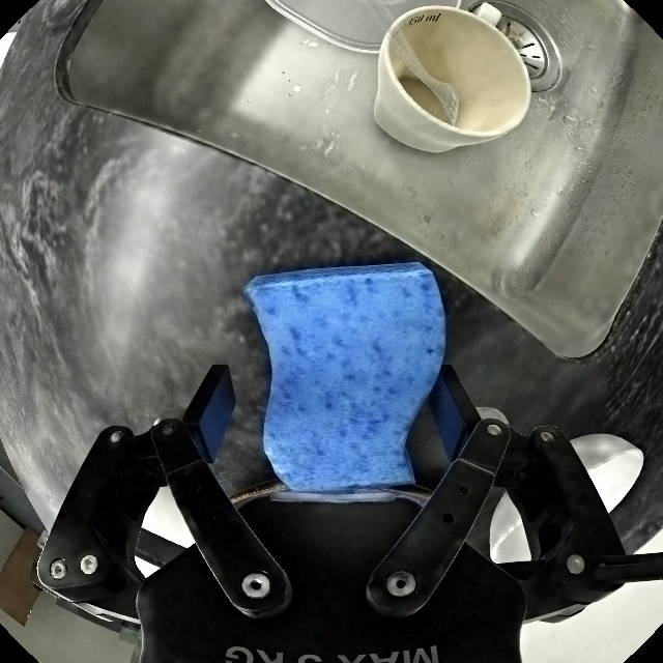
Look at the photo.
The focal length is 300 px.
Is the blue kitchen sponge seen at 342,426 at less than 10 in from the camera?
Yep.
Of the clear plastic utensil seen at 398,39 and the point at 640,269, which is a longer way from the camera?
The point at 640,269.
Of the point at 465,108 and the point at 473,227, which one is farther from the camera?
The point at 473,227.
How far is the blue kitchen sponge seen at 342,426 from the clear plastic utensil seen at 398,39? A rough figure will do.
8 in.
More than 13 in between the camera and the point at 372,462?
Nope.
